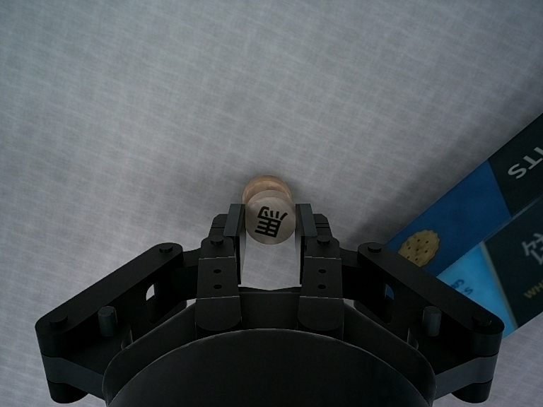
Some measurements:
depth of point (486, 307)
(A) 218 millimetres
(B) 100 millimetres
(A) 218 millimetres
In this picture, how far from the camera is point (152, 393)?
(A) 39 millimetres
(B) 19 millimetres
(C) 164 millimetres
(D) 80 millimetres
(D) 80 millimetres
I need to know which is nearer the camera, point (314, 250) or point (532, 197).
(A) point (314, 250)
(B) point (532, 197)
(A) point (314, 250)
